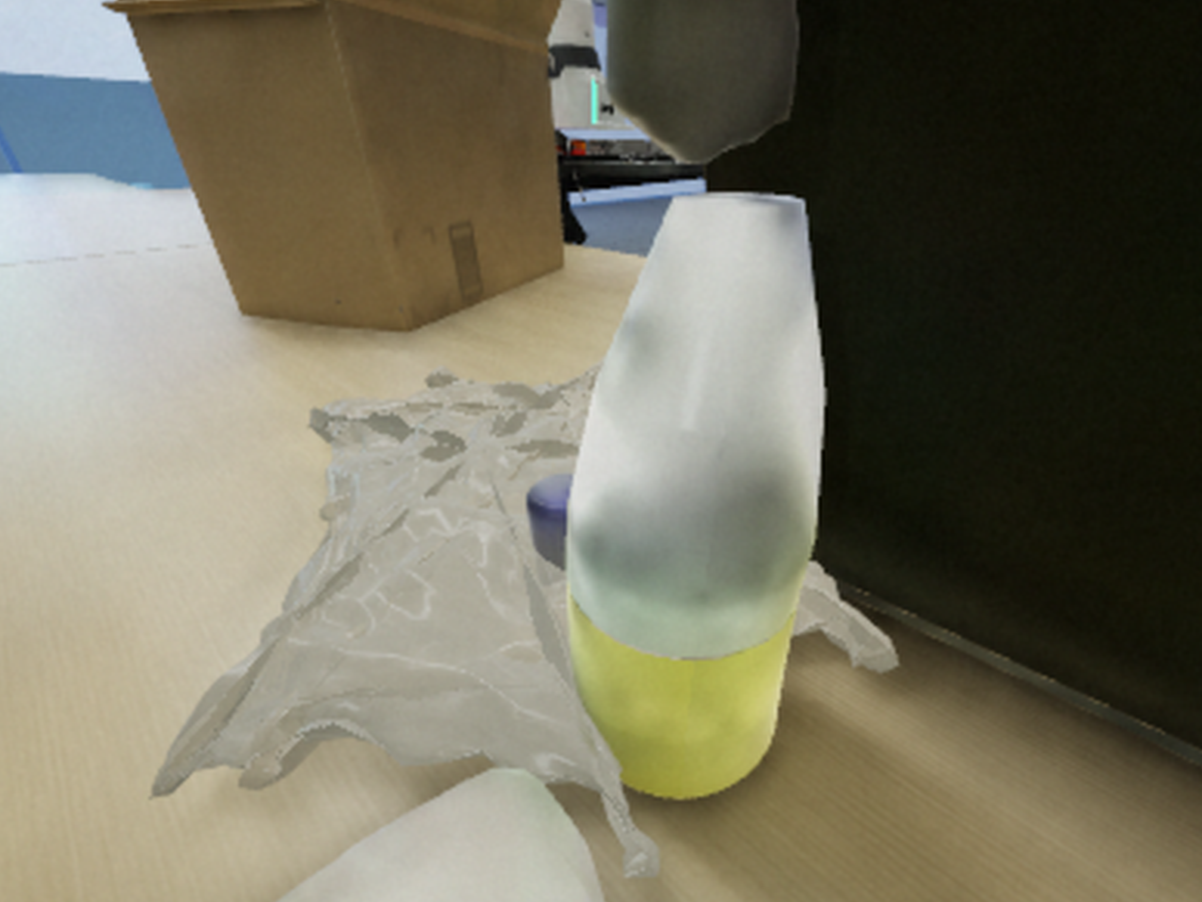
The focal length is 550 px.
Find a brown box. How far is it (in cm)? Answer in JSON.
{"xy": [323, 147], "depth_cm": 45.3}
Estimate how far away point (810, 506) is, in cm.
12.0
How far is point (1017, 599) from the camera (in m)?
0.16
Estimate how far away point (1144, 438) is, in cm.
11.9
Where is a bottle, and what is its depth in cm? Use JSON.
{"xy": [689, 438], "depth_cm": 10.3}
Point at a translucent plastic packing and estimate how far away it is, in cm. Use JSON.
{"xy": [478, 636], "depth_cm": 17.7}
